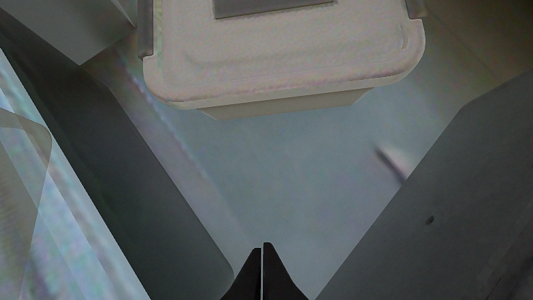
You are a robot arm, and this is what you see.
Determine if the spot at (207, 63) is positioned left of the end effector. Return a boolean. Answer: True
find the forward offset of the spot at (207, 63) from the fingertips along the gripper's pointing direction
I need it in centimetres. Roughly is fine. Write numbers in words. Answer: Nineteen centimetres.
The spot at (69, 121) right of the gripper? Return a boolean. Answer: False
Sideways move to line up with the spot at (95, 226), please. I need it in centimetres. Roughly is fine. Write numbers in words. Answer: Left: nine centimetres.
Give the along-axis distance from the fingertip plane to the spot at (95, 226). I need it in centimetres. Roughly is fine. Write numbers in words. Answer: Three centimetres.
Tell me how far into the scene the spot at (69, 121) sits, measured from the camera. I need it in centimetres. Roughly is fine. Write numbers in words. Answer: Twenty-three centimetres.
